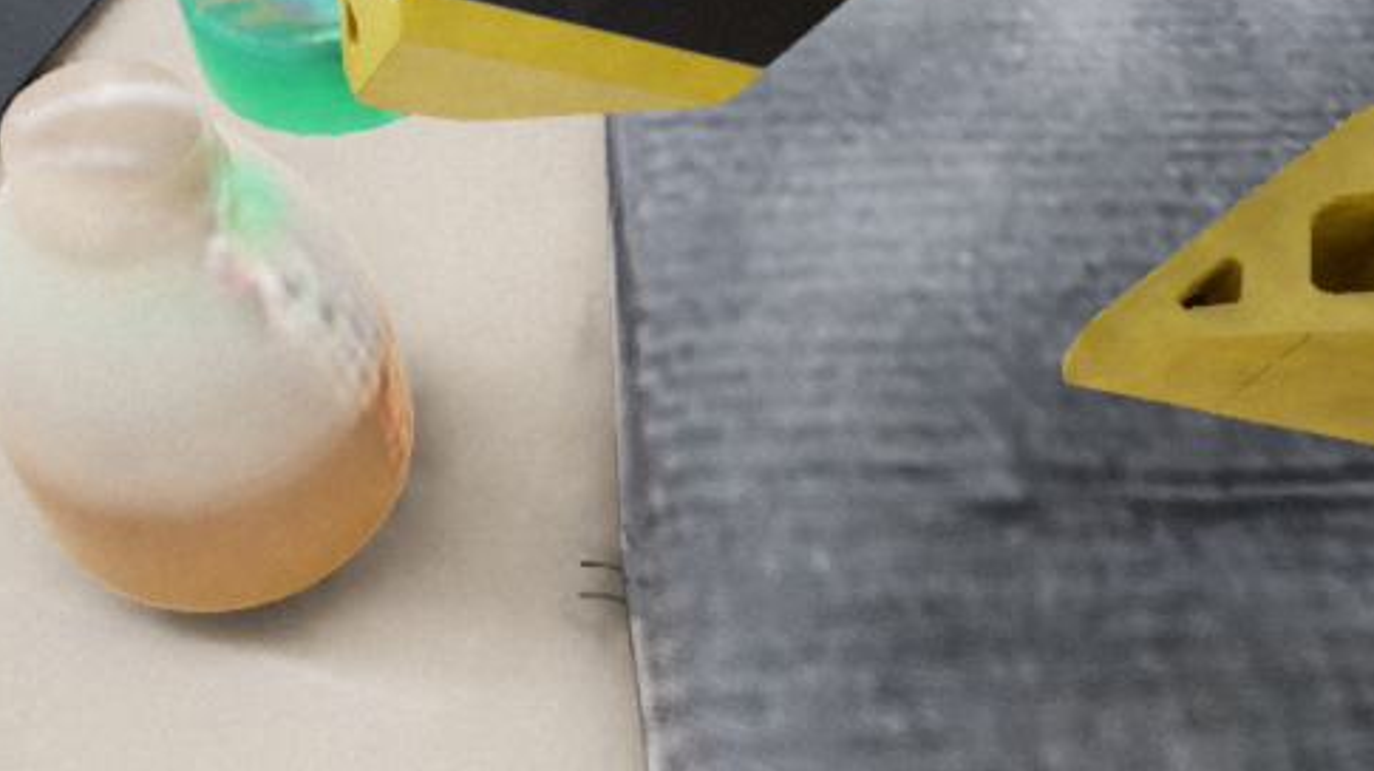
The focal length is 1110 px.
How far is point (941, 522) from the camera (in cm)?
21.5
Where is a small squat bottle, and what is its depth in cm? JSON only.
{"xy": [109, 290], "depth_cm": 14.3}
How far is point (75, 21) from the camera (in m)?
0.266
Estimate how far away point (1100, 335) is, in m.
0.124
